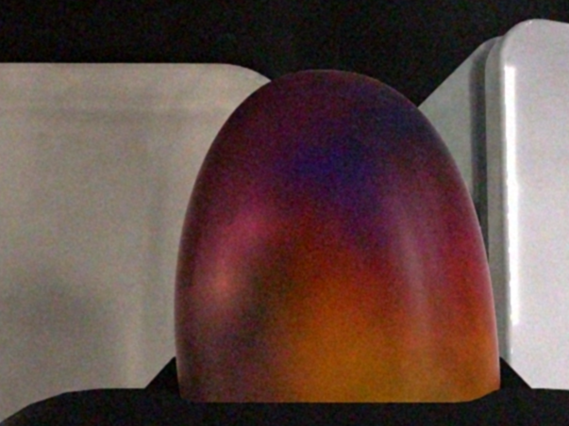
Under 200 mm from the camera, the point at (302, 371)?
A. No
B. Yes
B
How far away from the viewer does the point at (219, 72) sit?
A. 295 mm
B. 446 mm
A
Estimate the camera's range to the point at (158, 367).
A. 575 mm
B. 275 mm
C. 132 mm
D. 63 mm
B
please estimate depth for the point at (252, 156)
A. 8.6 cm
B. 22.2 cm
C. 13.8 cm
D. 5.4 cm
C
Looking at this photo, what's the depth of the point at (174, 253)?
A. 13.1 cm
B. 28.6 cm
B
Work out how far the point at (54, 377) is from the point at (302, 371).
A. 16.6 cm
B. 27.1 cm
A
